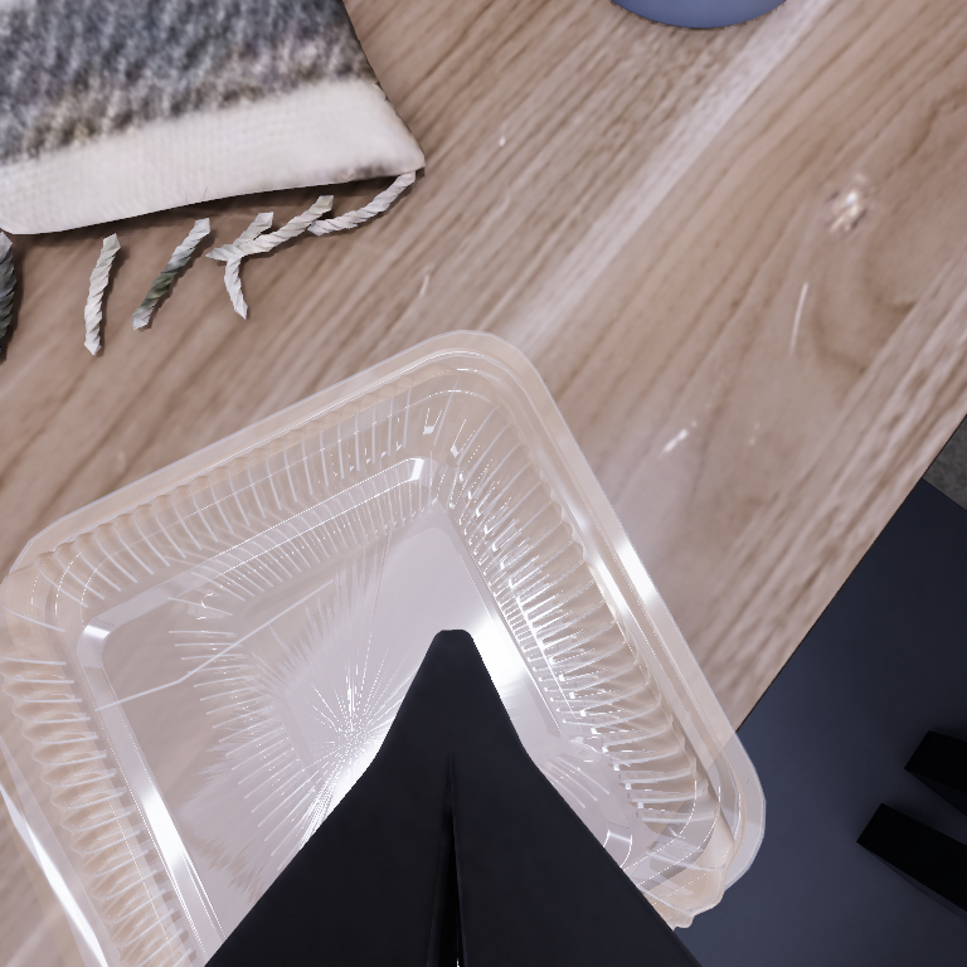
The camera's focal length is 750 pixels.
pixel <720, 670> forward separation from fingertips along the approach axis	0.06 meters
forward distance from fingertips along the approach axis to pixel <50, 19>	0.15 meters
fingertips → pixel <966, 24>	0.26 meters
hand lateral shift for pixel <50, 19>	left by 0.10 meters
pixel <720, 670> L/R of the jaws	right
